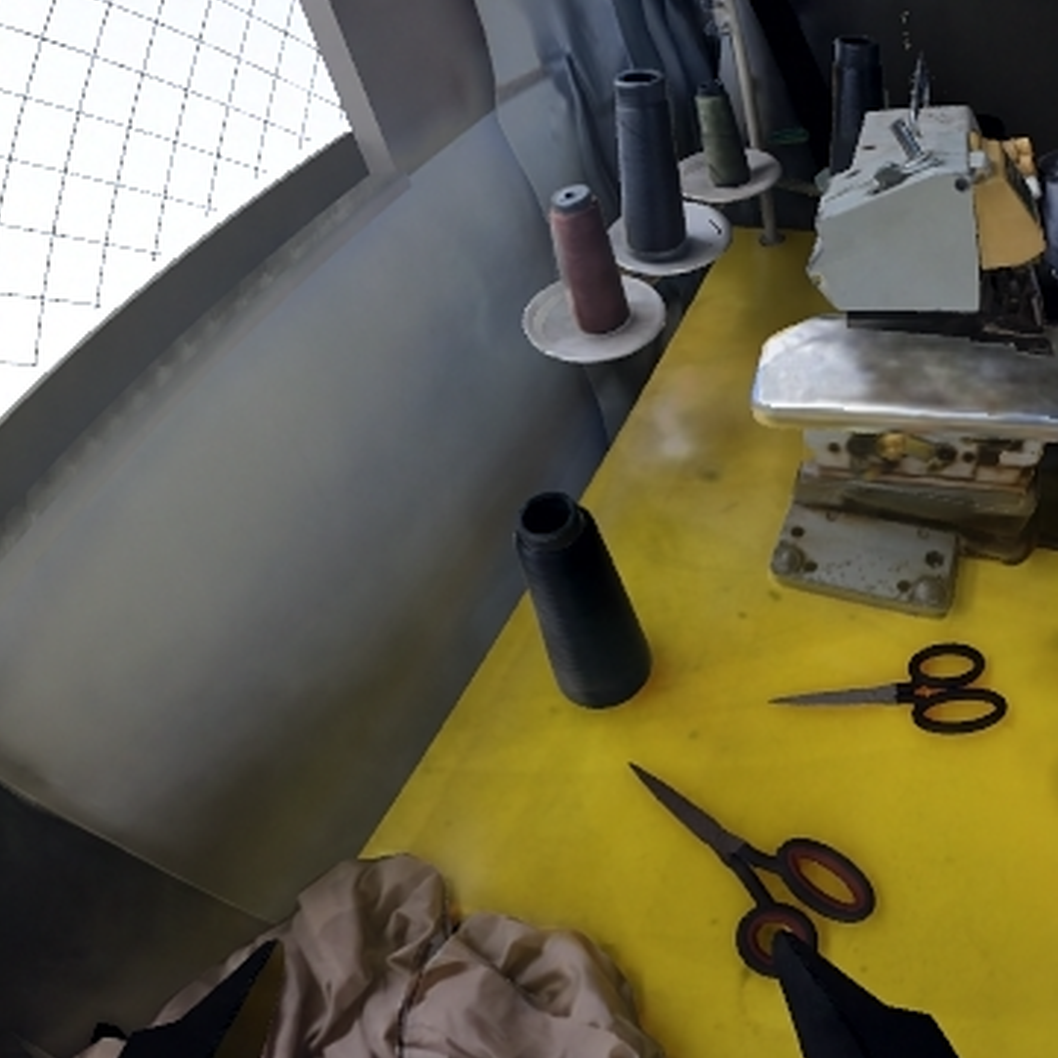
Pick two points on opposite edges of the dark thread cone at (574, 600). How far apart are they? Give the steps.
Real size ≈ 5.6 cm
Opposite edges: (536, 613), (623, 584)
Size in pixels = sqrt((623 - 536)^2 + (613 - 584)^2) = 92 px
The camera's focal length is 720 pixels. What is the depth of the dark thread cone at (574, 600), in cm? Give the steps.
Distance = focal length * real size / size in pixels = 720 * 5.6 / 92 = 43.8 cm
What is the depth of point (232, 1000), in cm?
7.9
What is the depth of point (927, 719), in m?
0.39
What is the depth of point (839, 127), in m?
0.62
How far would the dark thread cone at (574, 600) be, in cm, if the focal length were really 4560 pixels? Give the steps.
Distance = focal length * real size / size in pixels = 4560 * 5.6 / 92 = 277.6 cm
